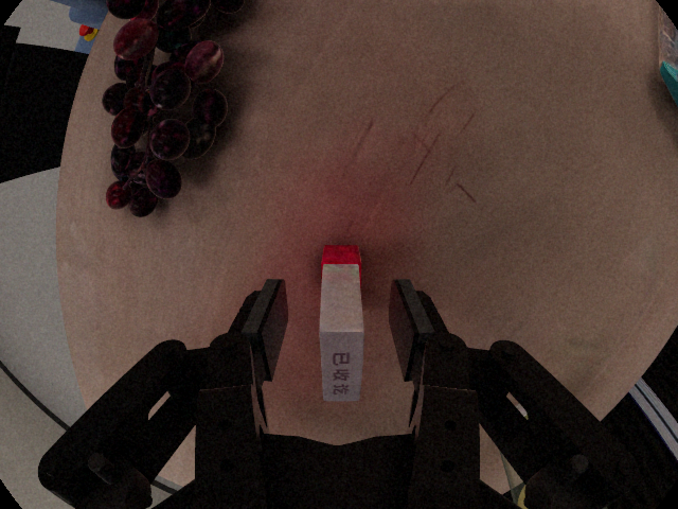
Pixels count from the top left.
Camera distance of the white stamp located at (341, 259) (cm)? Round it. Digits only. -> 12
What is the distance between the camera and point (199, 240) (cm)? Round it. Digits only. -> 14
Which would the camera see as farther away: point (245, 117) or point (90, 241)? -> point (90, 241)
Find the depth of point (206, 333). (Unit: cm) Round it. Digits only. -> 16
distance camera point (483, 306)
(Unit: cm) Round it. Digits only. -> 15
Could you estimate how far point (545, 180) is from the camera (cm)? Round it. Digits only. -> 12
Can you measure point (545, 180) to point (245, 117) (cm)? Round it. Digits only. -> 16
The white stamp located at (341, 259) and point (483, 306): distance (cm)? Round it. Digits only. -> 10
